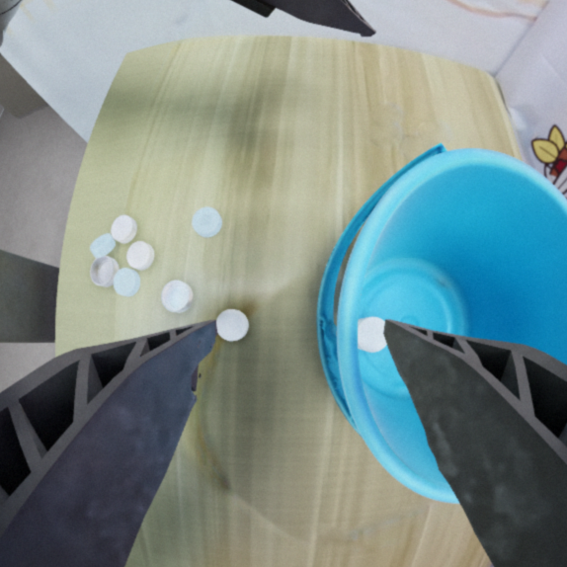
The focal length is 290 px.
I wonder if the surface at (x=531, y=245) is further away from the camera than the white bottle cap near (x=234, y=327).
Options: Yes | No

No

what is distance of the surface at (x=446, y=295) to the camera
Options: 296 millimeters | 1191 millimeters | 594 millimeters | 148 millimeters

296 millimeters

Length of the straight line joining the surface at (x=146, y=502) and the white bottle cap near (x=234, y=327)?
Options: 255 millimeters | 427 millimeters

255 millimeters

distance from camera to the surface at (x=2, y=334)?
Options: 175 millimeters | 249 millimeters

249 millimeters

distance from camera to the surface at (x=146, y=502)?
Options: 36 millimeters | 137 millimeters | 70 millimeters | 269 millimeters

36 millimeters

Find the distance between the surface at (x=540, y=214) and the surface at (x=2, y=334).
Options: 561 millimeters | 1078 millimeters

561 millimeters

